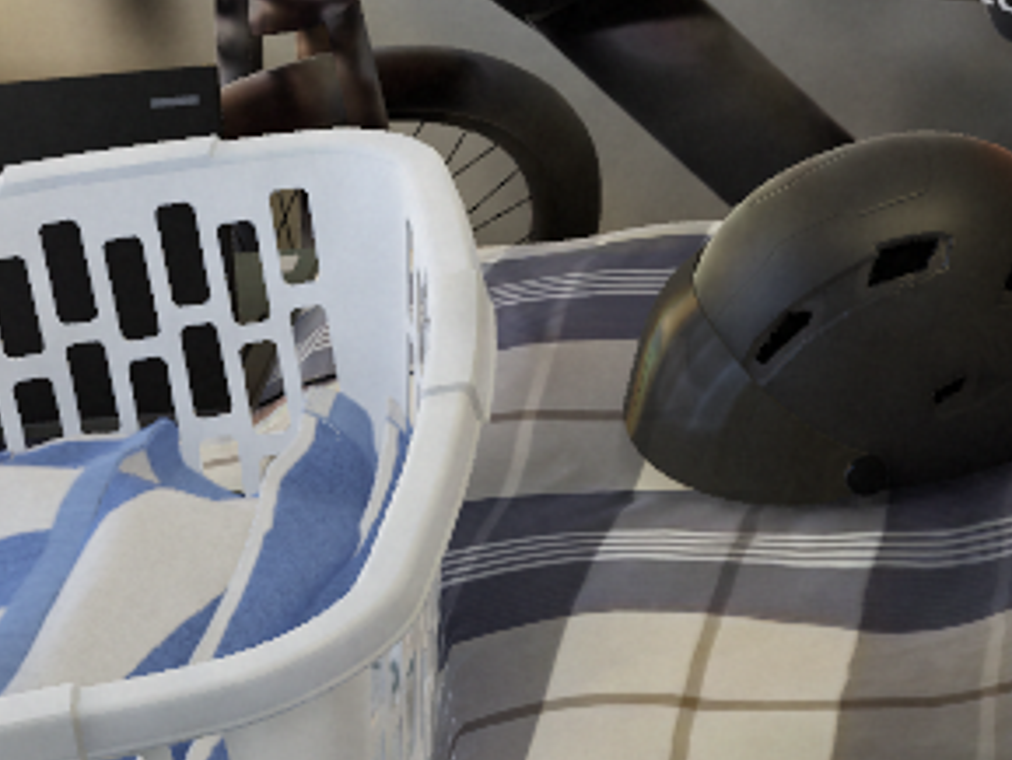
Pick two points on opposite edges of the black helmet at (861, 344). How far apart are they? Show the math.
Real span ≈ 19.9 cm
Endpoints: (822, 154), (892, 489)
Span in the image = sqrt((892 - 822)^2 + (489 - 154)^2) = 342 px
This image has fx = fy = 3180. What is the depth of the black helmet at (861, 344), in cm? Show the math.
Distance from the camera = focal length * real span / span in the image = 3180 * 19.9 / 342 = 185.0 cm
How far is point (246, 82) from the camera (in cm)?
255.4
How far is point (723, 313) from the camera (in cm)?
184.4
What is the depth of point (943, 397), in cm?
181.9
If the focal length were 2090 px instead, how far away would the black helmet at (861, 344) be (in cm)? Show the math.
Distance from the camera = focal length * real span / span in the image = 2090 * 19.9 / 342 = 121.6 cm
